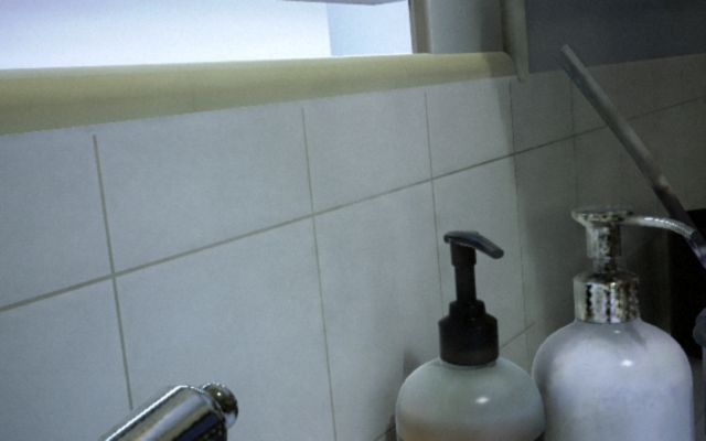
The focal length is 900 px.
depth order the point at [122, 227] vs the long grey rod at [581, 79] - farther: the long grey rod at [581, 79]
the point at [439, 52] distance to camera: 18.9 in
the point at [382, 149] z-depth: 16.4 in
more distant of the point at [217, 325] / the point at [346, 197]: the point at [346, 197]
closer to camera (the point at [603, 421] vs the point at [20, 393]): the point at [20, 393]
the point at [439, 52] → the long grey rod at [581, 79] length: 6.2 in
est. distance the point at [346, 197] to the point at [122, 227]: 5.1 in
